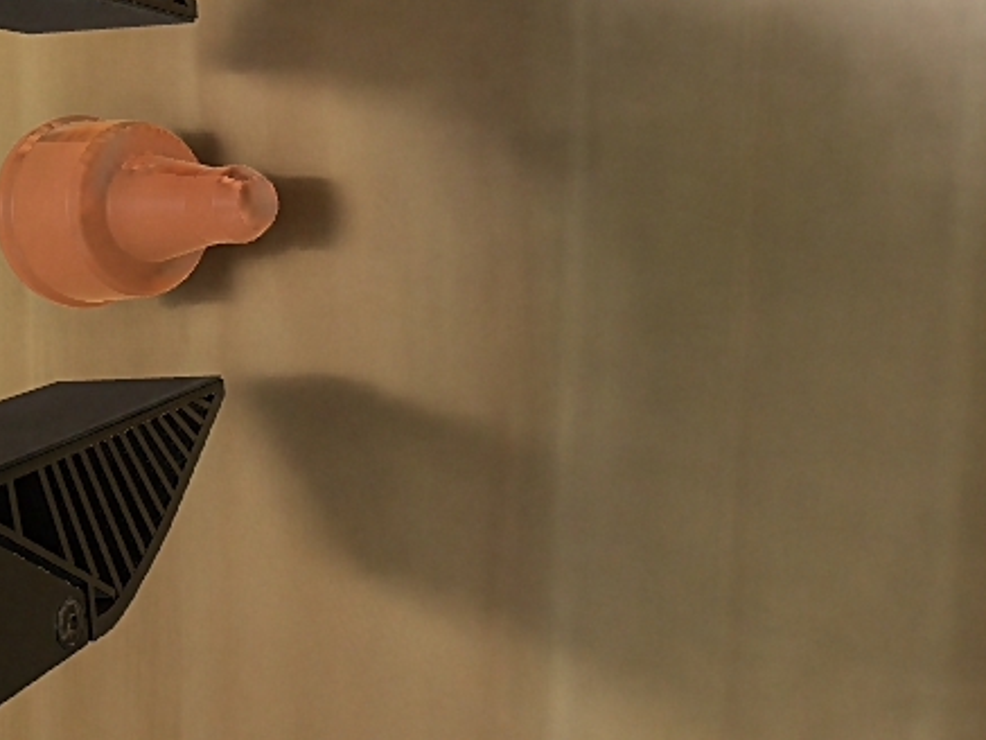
does the gripper need to shift left to line up with the surface at [32, 141]
[A] No
[B] Yes
Answer: [B] Yes
In the tool frame, what's the up-or-down component of the offset to the surface at [32, 141] from the tool axis?
Answer: up: 1.0 centimetres
I need the approach-axis distance from the fingertips to the surface at [32, 141].
Answer: 0.8 centimetres
Looking at this frame, how far are the fingertips from the surface at [156, 154]?
Answer: 1.5 centimetres
